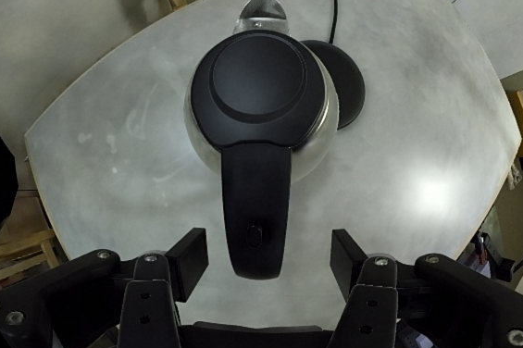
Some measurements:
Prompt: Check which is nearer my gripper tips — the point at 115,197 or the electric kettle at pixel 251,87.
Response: the electric kettle at pixel 251,87

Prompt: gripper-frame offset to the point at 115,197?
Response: left by 252 mm, then down by 19 mm, then forward by 177 mm

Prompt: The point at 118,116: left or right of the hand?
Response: left

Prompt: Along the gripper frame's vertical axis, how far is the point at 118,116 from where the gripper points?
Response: up by 112 mm

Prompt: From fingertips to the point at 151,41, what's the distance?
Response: 391 mm

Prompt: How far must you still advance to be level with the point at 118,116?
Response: 190 mm

